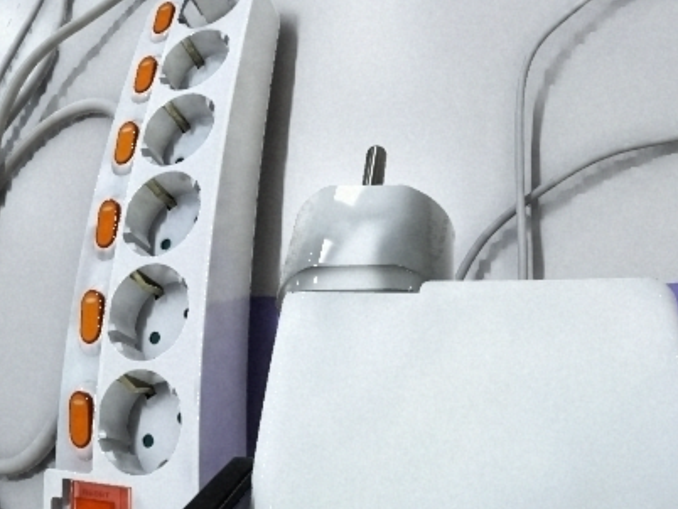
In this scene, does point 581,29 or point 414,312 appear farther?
point 581,29

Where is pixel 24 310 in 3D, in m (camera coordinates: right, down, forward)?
(-0.177, 0.035, 0.292)

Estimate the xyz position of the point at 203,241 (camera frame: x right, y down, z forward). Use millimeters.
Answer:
(-52, -4, 219)

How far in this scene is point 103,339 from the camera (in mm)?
216

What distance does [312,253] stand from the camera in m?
0.105

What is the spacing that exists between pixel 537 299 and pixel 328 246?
38mm

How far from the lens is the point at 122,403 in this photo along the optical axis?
216mm

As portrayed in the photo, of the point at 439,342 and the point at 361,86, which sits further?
the point at 361,86

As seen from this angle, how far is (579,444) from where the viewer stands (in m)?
0.077

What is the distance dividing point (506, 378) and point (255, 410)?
16.2cm

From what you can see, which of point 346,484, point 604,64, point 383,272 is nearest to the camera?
point 346,484

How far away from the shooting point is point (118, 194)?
9.90 inches

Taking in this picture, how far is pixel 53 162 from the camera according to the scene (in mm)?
333

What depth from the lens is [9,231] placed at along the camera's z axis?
32.2 cm

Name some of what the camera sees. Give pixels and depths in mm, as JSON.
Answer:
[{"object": "white plug", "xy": [206, 2], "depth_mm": 270}, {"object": "white power strip", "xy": [167, 236], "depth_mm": 249}, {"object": "thin white cable", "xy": [523, 199], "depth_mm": 211}]

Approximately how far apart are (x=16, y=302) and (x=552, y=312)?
11.87 inches

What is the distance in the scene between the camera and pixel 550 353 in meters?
0.088

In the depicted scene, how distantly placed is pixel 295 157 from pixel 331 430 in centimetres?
20.4
